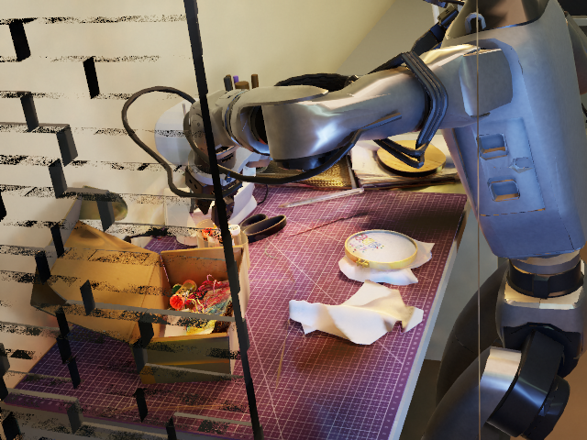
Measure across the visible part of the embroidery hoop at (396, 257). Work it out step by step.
Physical size ≈ 11.3 cm
Endpoints: (344, 253), (428, 260)
Apparent size = √((428 - 344)² + (260 - 253)²) = 84 px
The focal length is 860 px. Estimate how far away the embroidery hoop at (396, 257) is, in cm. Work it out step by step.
Depth = focal length · physical size / apparent size = 860 · 11.3 / 84 = 115.7 cm
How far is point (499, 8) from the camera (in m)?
0.913
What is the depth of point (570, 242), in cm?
100.1
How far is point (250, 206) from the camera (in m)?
1.365
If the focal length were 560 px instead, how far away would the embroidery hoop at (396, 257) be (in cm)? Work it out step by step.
Depth = focal length · physical size / apparent size = 560 · 11.3 / 84 = 75.3 cm
